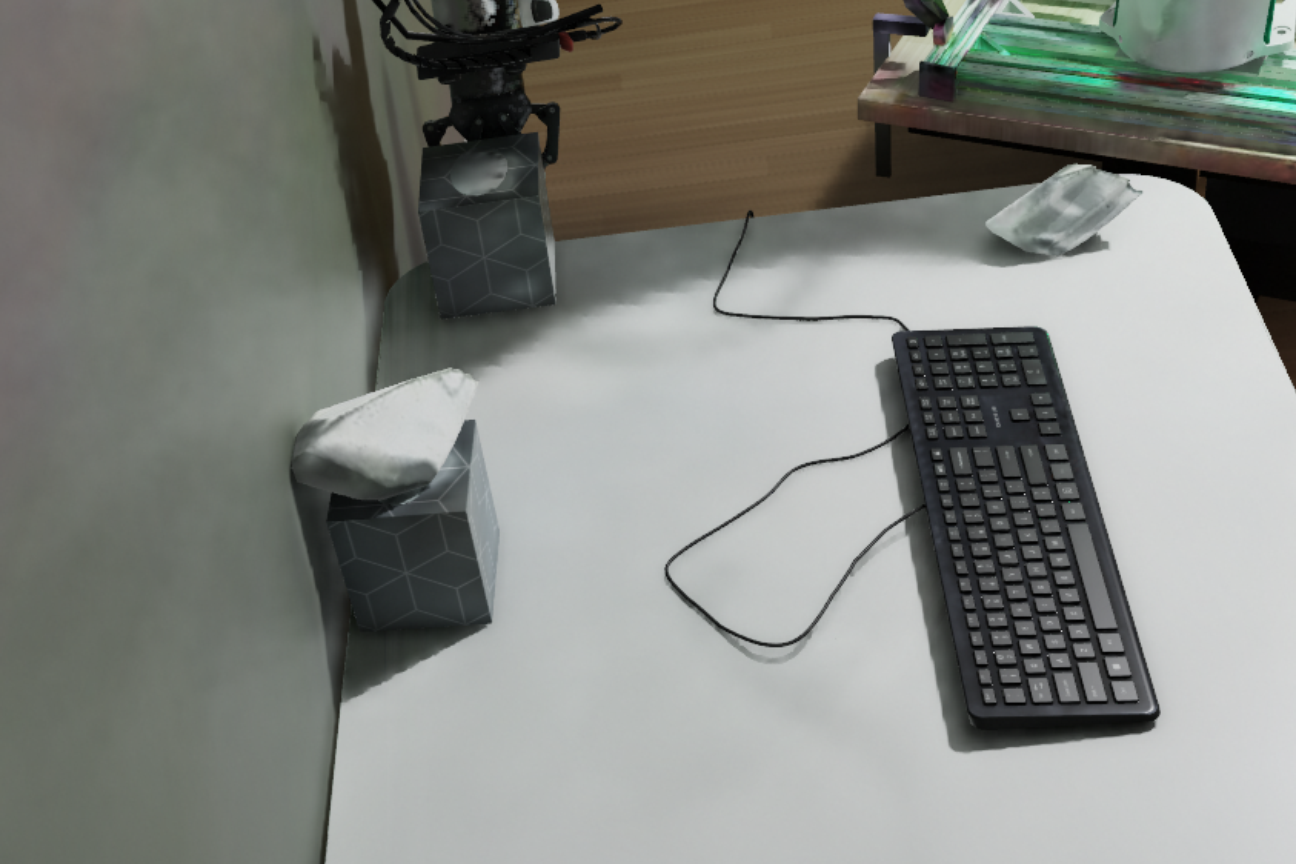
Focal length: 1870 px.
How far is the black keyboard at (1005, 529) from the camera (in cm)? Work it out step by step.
True span ≈ 13.9 cm
Opposite edges: (933, 544), (1100, 510)
Span in pixels = √((1100 - 933)² + (544 - 510)²) = 170 px
Depth = focal length · true span / span in pixels = 1870 · 13.9 / 170 = 152.9 cm
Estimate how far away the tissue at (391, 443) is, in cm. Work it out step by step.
True span ≈ 8.3 cm
Opposite edges: (374, 392), (407, 491)
Span in pixels = √((407 - 374)² + (491 - 392)²) = 104 px
Depth = focal length · true span / span in pixels = 1870 · 8.3 / 104 = 149.2 cm
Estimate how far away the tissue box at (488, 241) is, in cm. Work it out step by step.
True span ≈ 17.1 cm
Opposite edges: (474, 140), (498, 311)
Span in pixels = √((498 - 474)² + (311 - 140)²) = 173 px
Depth = focal length · true span / span in pixels = 1870 · 17.1 / 173 = 184.8 cm
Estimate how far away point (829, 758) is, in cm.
138.7
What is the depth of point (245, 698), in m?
1.24
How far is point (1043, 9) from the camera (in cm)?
207.9
